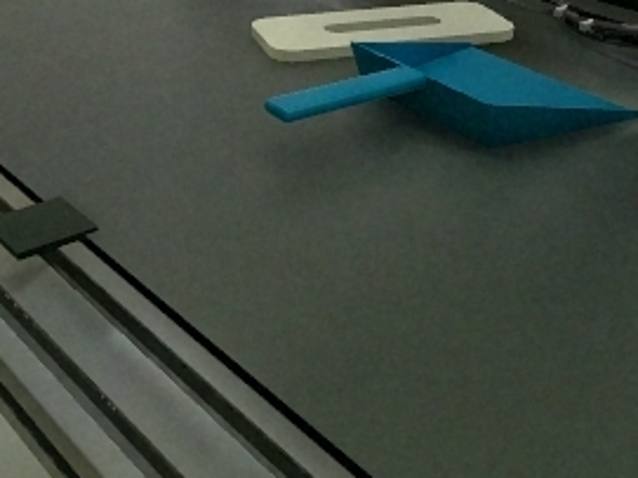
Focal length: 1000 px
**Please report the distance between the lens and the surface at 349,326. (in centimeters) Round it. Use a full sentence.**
In camera coordinates, the surface at 349,326 has a depth of 36 centimeters.

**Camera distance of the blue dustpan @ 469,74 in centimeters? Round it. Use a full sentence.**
The blue dustpan @ 469,74 lies at roughly 58 centimeters from the camera.

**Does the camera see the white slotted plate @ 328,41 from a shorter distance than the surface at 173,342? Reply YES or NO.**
NO

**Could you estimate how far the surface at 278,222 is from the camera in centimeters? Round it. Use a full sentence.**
From the viewpoint of this photo, the surface at 278,222 is 42 centimeters away.

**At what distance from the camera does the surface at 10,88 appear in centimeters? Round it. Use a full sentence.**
The depth of the surface at 10,88 is 55 centimeters.

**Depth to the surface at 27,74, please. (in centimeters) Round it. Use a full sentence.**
The depth of the surface at 27,74 is 57 centimeters.

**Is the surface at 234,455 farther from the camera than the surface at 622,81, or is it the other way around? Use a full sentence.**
Ranking the surface at 234,455 and the surface at 622,81 by depth, the farther comes out as the surface at 622,81.

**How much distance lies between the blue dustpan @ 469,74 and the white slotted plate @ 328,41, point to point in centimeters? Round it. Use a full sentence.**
The distance separating the blue dustpan @ 469,74 and the white slotted plate @ 328,41 is roughly 9 centimeters.

